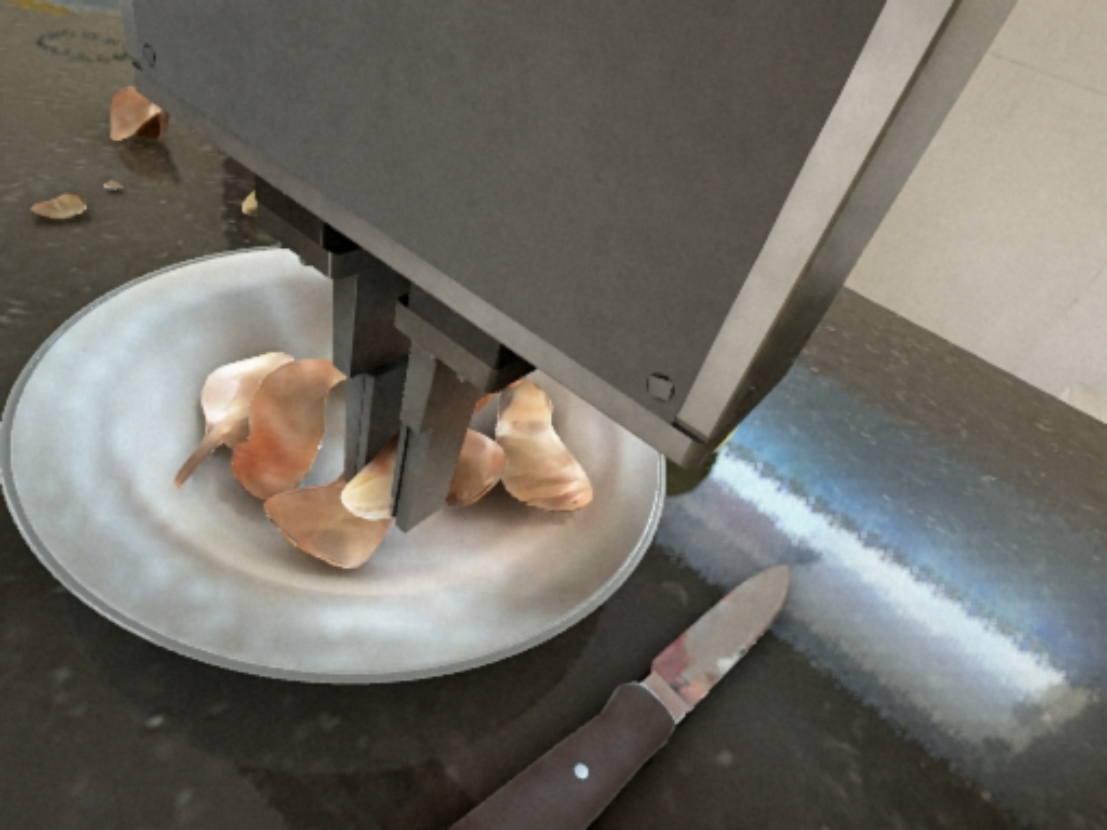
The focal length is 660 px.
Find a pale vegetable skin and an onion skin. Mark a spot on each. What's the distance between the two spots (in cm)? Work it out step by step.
Pale vegetable skin: at (228, 422), depth ≈ 24.2 cm
Onion skin: at (277, 409), depth ≈ 25.3 cm
Difference across the image ≈ 1.4 cm
Depth difference = 25.3 - 24.2 = 1.1 cm
Straight-line distance = √(difference across the image² + depth difference²) = √(1.4² + 1.1²) = 1.8 cm
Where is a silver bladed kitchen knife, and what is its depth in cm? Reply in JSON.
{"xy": [539, 798], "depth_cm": 17.0}
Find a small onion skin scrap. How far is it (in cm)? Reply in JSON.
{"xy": [74, 202], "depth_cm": 34.1}
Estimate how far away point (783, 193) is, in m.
0.07
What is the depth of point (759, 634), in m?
0.24
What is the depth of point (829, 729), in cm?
22.4
